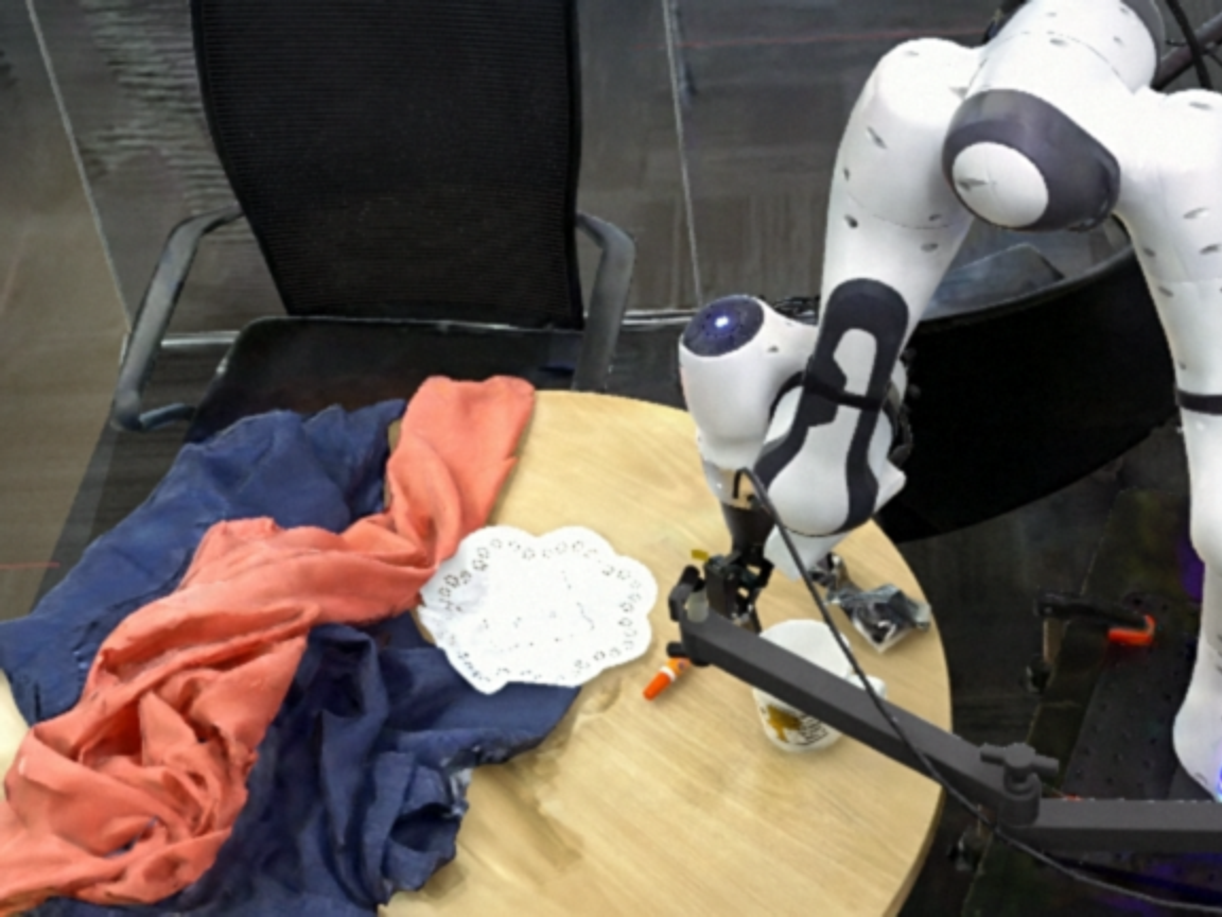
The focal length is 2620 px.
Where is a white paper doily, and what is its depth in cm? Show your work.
Pixel: (525, 591)
Opposite edges: (418, 610), (648, 610)
Size in the image = 648 - 418 = 230 px
Actual size: about 21.7 cm
Depth = focal length * actual size / size in the image = 2620 * 21.7 / 230 = 247.2 cm
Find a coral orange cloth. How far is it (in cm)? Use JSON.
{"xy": [100, 788], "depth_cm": 225.9}
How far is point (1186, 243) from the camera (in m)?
1.770
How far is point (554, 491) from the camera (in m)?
2.630
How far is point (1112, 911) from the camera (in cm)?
209.5
